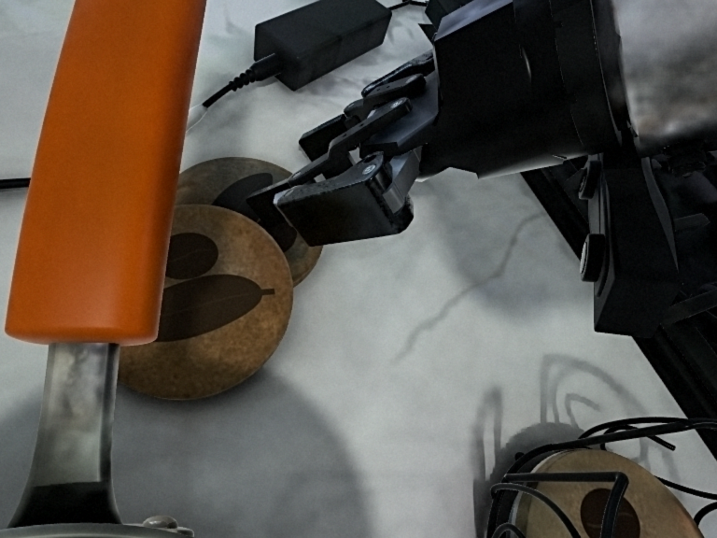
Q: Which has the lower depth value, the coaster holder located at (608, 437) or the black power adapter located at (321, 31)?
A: the coaster holder
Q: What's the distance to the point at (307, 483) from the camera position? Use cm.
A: 18.7 cm
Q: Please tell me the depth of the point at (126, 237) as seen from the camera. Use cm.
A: 8.4 cm
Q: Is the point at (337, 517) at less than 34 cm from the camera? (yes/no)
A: yes
